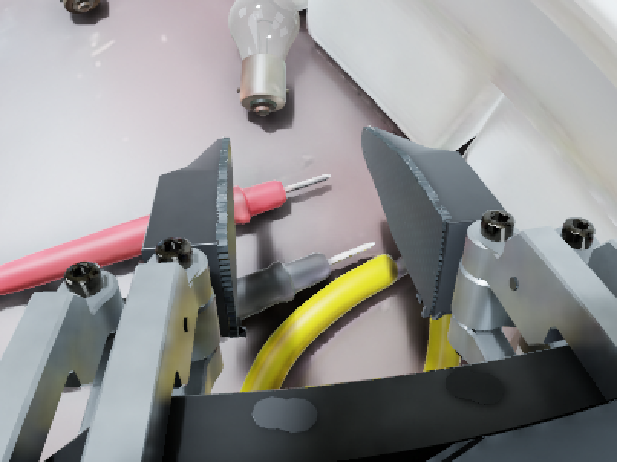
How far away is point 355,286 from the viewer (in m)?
0.15

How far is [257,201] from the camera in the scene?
0.16 metres

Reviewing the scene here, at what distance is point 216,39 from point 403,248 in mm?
120

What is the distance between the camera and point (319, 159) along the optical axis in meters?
0.17

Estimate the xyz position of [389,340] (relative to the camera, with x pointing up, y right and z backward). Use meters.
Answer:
(-0.033, 0.025, -0.158)

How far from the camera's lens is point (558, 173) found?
0.13 metres

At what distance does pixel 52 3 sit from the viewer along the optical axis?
182 millimetres

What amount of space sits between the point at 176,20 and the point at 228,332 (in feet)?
0.47

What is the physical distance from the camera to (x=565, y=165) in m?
0.12

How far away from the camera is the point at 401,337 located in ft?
0.52

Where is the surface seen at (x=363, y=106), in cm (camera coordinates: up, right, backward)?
(4.4, 2.0, -18.3)

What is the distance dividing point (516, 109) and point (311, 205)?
72mm

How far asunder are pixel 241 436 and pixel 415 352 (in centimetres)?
11.8

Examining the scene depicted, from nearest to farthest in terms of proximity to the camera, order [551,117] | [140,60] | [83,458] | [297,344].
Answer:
[83,458] → [551,117] → [297,344] → [140,60]

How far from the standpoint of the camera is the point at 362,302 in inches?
6.33

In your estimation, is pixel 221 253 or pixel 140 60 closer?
pixel 221 253

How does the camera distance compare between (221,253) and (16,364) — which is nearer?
(16,364)
